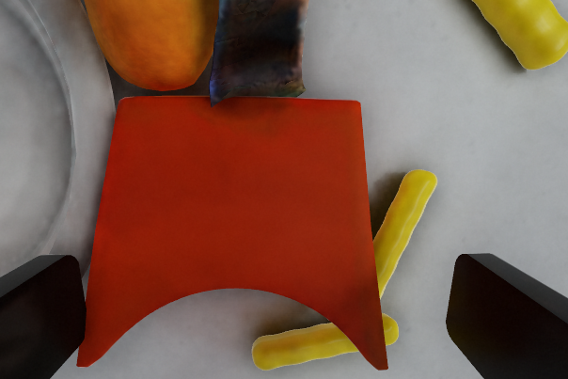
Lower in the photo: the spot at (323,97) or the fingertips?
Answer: The fingertips
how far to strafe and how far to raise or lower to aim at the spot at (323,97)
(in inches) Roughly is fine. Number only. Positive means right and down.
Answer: 1, -2
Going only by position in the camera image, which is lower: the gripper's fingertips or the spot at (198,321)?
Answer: The spot at (198,321)
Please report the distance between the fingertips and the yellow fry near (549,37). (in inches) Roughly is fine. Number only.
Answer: 4
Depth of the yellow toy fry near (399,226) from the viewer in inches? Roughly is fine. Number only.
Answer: 4
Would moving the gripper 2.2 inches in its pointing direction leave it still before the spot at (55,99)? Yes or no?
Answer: No
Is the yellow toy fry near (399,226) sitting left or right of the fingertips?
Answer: right
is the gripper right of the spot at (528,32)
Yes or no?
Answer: No
